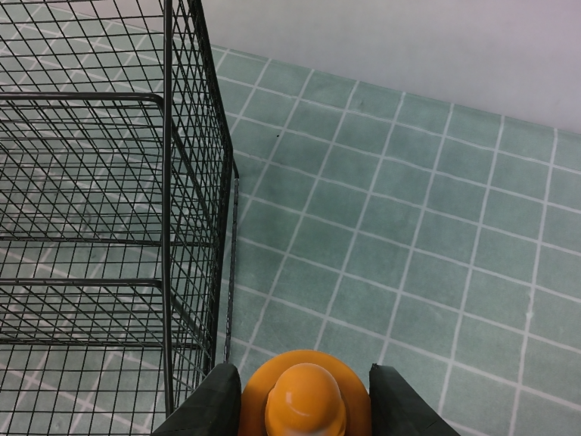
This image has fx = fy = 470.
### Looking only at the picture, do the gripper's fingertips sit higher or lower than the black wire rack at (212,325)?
The gripper's fingertips are lower in the picture.

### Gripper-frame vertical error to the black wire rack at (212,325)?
Go 73 mm down.

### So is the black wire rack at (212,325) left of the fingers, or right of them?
It's left for the black wire rack at (212,325).

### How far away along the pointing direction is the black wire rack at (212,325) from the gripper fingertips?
Roughly 181 mm ahead of the tips.

